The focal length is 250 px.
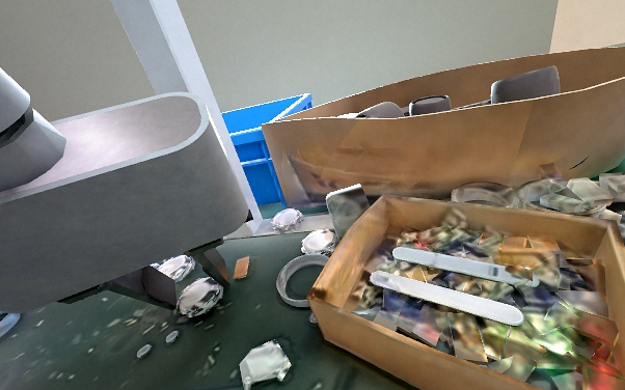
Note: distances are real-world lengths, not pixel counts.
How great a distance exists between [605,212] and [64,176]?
14.37 inches

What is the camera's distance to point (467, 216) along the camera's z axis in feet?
0.707

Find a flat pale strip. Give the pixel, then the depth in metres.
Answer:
(400, 253), 0.211 metres

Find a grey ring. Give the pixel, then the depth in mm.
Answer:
[281, 278], 250 mm

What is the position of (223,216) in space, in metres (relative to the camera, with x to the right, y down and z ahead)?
(-0.055, 0.013, 0.160)

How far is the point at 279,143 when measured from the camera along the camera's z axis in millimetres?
339

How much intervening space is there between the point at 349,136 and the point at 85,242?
0.229m

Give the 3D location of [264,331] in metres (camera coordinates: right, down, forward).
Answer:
(-0.040, 0.113, 0.210)

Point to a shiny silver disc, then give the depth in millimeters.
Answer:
(191, 295), 249 millimeters

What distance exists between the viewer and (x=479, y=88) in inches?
15.18

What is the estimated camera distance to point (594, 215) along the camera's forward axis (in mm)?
201

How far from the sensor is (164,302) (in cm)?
23.3

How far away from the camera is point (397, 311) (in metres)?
0.176

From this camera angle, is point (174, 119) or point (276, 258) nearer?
point (174, 119)

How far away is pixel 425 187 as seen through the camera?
30.9 centimetres

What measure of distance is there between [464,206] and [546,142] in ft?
0.348

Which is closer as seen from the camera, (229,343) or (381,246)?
(229,343)

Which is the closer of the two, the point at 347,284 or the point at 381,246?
the point at 347,284

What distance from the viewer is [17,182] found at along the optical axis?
10.2 cm

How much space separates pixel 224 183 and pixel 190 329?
0.166m
